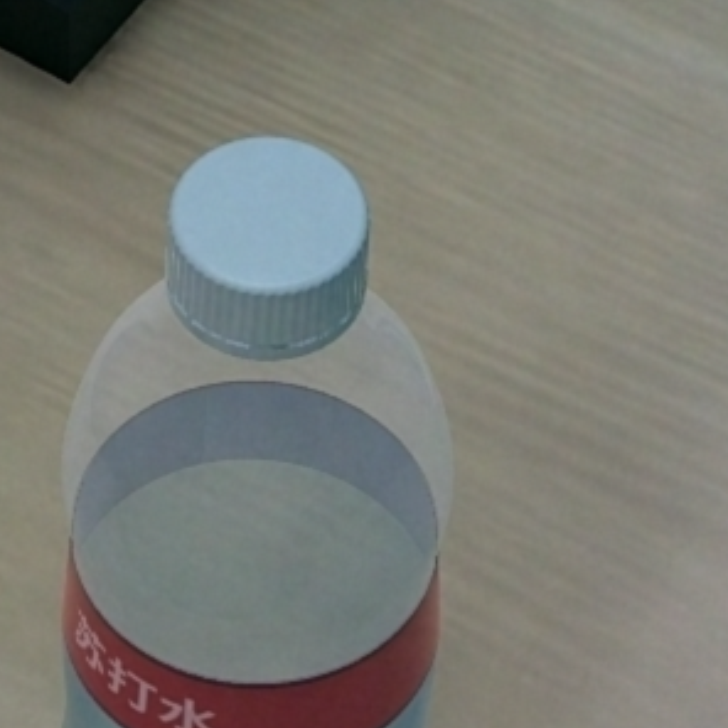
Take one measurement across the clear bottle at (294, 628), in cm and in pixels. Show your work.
Actual span: about 6.1 cm
Opposite edges: (61, 617), (440, 635)
Span in the image = sqrt((440 - 61)^2 + (635 - 617)^2) = 379 px
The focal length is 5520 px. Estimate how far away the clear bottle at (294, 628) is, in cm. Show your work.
Distance from the camera = focal length * actual span / span in the image = 5520 * 6.1 / 379 = 88.8 cm
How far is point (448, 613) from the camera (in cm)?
98.3
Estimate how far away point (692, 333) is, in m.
1.020
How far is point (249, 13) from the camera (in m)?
1.063
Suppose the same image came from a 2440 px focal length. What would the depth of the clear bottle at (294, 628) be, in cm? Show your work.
Distance from the camera = focal length * actual span / span in the image = 2440 * 6.1 / 379 = 39.3 cm
